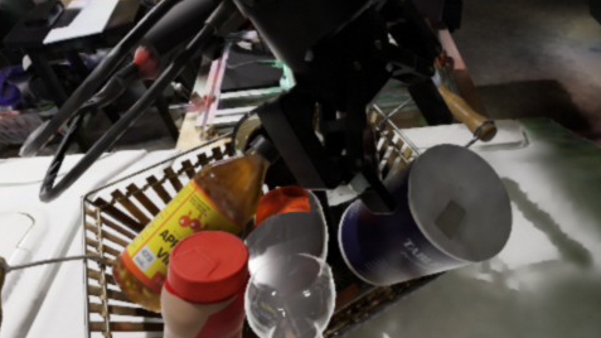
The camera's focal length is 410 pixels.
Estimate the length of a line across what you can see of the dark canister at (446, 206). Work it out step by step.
Actual span ≈ 15.2 cm
Endpoints: (338, 234), (506, 191)
Span in the image = √((506 - 338)² + (234 - 191)²) = 173 px
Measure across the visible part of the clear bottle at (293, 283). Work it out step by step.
Actual span ≈ 6.6 cm
Endpoints: (248, 284), (333, 283)
Span in the image = √((333 - 248)² + (284 - 283)²) = 85 px
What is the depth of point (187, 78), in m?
1.960
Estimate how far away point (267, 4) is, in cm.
22.1
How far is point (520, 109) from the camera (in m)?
1.875
